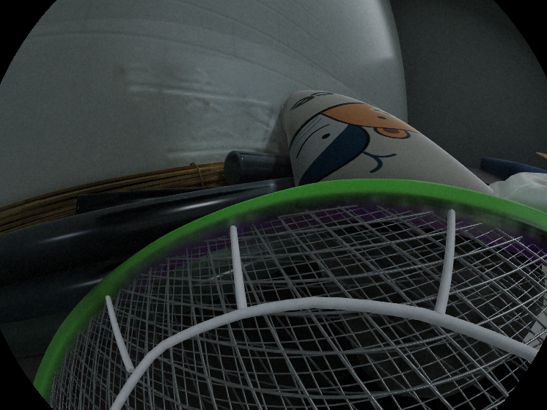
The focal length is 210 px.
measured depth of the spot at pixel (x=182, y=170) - 19.8 cm
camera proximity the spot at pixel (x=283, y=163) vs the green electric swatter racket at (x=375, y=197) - the green electric swatter racket at (x=375, y=197)
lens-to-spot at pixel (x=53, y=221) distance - 8.0 cm
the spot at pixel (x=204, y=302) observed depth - 11.9 cm
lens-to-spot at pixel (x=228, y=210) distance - 8.6 cm
